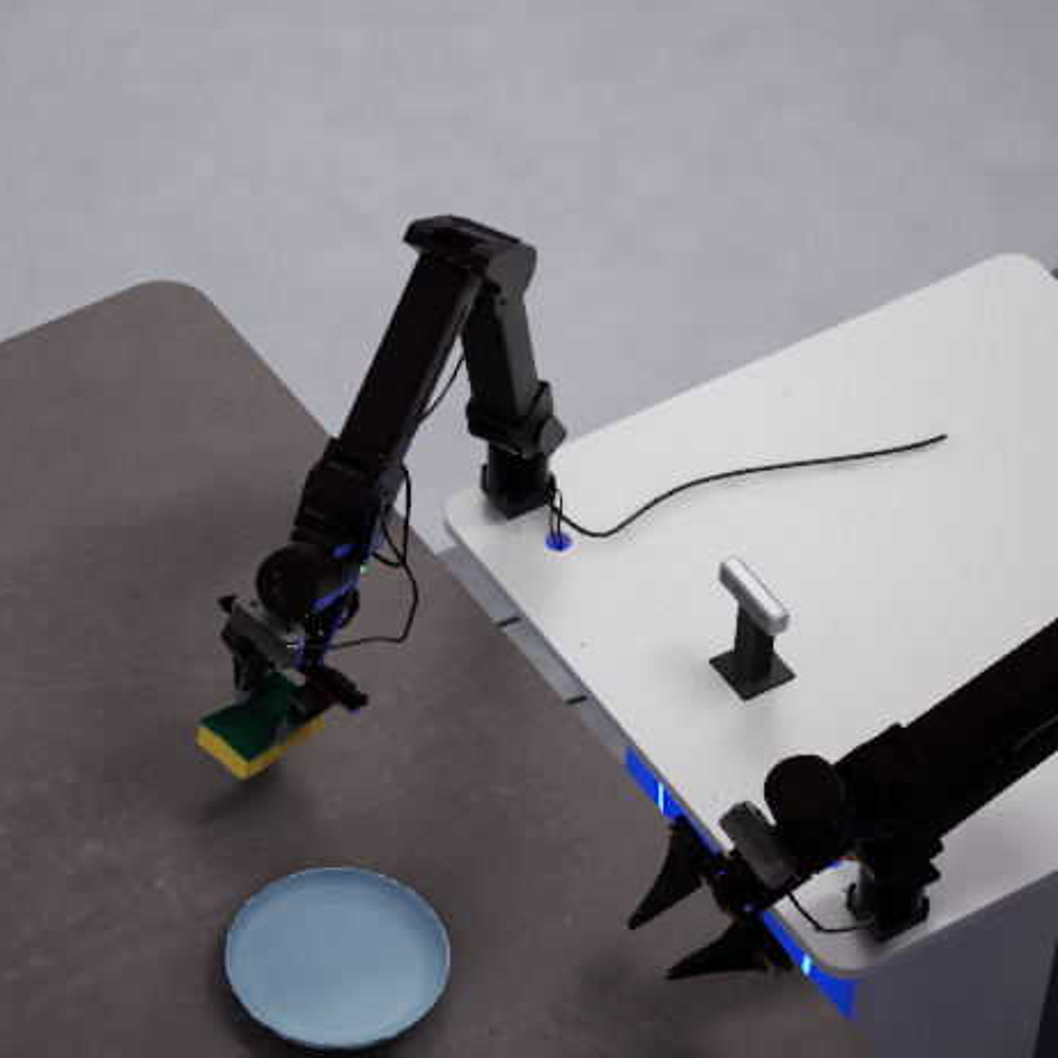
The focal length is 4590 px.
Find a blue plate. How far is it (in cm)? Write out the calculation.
Location: (343, 932)
Opposite edges: (225, 958), (449, 958)
Span in pixels = 449 − 225 = 224 px
True span ≈ 19.7 cm
Distance from the camera = focal length × true span ÷ span in pixels = 4590 × 19.7 ÷ 224 = 403.7 cm
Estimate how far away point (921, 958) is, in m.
4.430
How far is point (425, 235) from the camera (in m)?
4.073
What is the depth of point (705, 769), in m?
4.241
